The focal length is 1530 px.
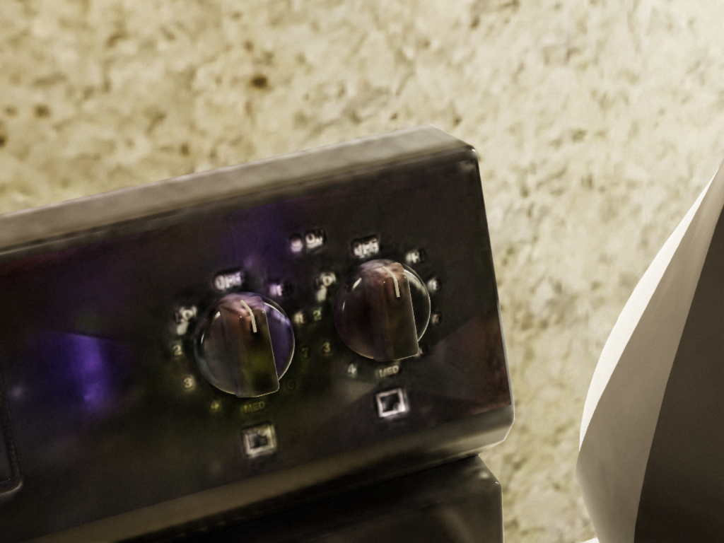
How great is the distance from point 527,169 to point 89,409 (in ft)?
1.031

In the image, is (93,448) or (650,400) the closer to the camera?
(650,400)

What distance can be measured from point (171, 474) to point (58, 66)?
214 millimetres

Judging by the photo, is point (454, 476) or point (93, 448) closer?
point (93, 448)

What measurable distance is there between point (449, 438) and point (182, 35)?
25.3 cm

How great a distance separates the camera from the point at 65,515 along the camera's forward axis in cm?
74.0

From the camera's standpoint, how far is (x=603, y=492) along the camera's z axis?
0.922 feet

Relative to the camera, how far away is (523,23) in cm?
86.8

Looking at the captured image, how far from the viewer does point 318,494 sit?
808 mm

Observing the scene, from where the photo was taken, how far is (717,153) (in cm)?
95.9

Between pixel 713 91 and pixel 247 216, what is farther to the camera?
pixel 713 91

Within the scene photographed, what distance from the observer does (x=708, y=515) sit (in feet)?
0.858

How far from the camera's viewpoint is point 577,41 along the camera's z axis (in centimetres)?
88.7

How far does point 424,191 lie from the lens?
30.75 inches

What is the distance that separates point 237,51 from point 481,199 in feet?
0.496

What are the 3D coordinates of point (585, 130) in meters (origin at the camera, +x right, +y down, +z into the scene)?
(0.134, -0.084, 0.914)

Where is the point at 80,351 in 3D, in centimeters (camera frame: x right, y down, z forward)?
(-13.4, 3.8, 73.1)

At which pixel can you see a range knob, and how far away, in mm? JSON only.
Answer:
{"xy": [377, 300], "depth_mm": 757}
